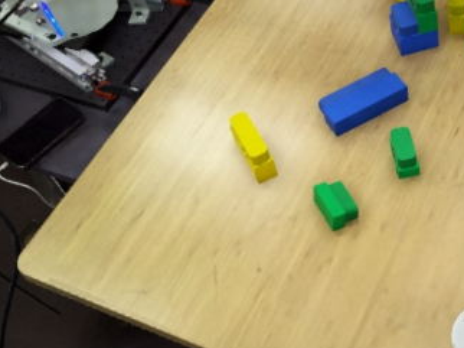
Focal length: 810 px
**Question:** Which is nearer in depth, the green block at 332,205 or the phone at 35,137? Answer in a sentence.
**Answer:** The green block is closest.

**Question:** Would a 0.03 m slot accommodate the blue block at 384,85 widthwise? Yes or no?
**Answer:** no

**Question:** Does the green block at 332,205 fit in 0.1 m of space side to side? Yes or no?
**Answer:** yes

